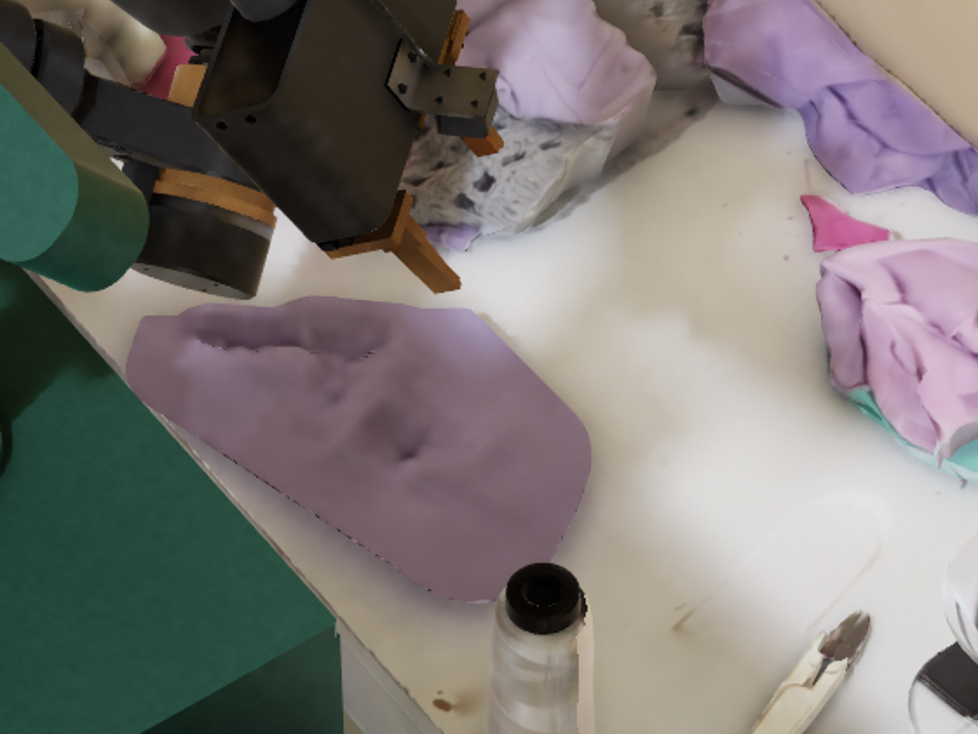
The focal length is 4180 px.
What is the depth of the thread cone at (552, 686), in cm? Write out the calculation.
Actual span: about 4.7 cm
Edge pixels: (490, 686), (592, 686)
Span in pixels = 592 - 490 = 102 px
Depth = focal length * actual span / span in pixels = 4180 * 4.7 / 102 = 192.6 cm
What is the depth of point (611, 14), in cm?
231.2
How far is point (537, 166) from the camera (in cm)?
221.5
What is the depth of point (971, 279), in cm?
216.5
